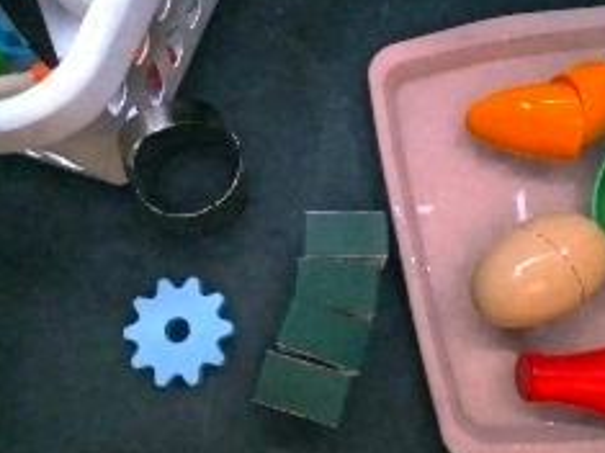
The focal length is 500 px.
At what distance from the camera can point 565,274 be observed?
204 mm

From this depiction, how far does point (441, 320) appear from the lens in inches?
9.44

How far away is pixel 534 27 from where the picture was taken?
0.911ft

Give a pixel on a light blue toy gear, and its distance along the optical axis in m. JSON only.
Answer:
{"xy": [153, 348], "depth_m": 0.233}

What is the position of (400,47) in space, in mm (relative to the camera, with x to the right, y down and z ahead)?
(50, -94, 277)

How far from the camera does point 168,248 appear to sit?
259mm

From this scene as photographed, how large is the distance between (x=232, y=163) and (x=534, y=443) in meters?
0.20

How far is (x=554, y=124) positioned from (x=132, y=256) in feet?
0.70

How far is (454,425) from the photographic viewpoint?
214 millimetres

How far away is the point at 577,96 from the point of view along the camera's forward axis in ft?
0.76

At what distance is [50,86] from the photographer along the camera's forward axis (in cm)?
15.8

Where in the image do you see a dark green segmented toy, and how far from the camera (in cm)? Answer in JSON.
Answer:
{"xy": [294, 387], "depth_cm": 19.8}

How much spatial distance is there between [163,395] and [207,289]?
0.184ft

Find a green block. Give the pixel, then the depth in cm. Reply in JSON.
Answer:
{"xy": [351, 338], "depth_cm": 20.4}

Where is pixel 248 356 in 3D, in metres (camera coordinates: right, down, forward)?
(-0.028, 0.065, 0.240)

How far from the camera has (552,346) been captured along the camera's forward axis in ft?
0.77

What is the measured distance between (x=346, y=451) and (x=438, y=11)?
244mm
